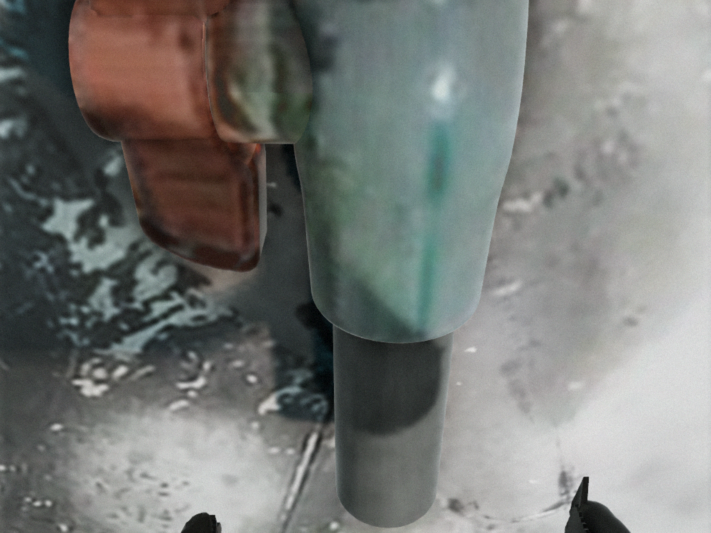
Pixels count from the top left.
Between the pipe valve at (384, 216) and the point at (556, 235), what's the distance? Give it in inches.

Roughly 2.1 inches

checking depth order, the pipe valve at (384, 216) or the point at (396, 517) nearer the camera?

The pipe valve at (384, 216)

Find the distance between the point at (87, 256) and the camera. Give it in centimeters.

Roughly 13.4 centimeters

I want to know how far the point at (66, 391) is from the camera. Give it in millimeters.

Roughly 154 millimeters

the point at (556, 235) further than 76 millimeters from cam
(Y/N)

Y

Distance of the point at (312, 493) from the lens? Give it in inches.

Roughly 6.9 inches

